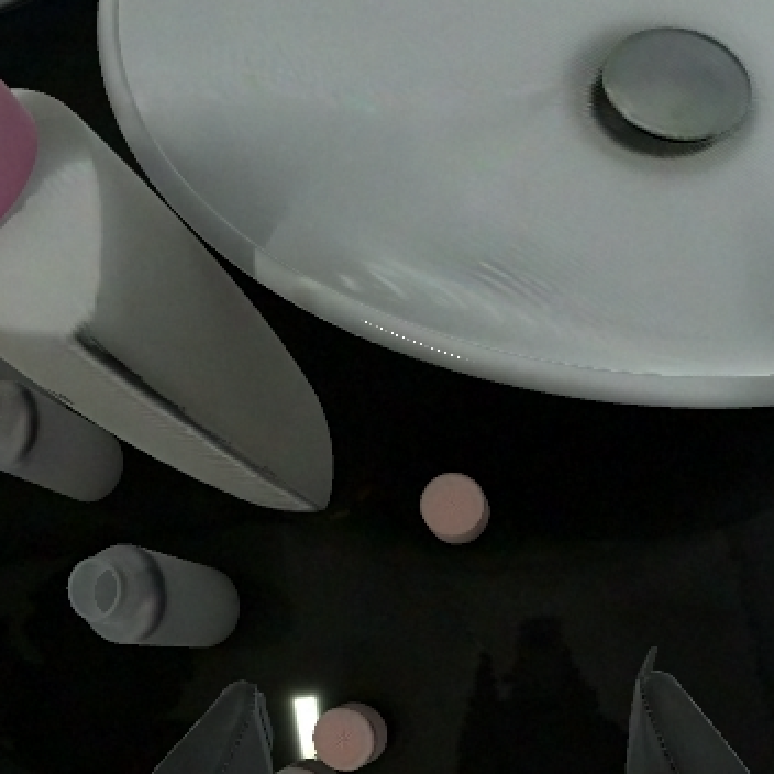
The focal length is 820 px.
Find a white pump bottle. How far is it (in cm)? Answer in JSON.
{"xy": [100, 333], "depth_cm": 15.1}
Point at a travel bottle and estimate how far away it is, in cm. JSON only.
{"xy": [64, 449], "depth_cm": 27.9}
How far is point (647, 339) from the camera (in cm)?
27.1
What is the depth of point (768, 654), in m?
0.28
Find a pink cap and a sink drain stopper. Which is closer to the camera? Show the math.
Pink cap: at (458, 506), depth ≈ 29.2 cm
Sink drain stopper: at (700, 91), depth ≈ 33.5 cm
Depths: 29.2 < 33.5
Closer to the camera: pink cap
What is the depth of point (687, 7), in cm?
35.4
